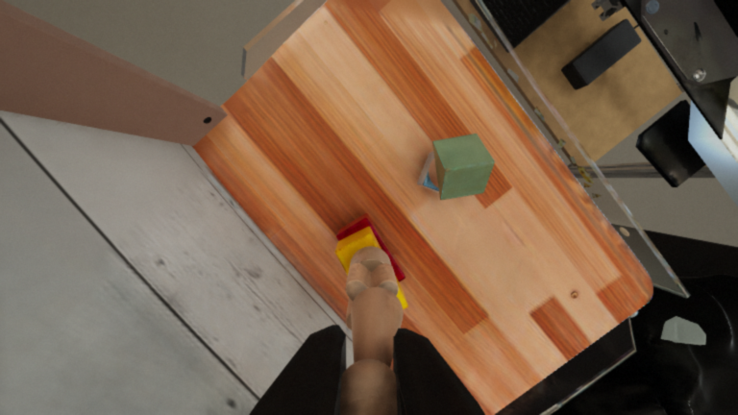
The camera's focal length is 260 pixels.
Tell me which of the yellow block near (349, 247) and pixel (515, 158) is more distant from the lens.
pixel (515, 158)
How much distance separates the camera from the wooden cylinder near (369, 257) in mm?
150
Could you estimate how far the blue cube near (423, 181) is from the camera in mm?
205
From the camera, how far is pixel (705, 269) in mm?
349
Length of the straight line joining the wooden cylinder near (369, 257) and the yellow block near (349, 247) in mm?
30
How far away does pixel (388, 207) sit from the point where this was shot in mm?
233
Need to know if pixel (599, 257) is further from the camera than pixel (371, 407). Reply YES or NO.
YES
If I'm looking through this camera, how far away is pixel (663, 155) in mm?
247
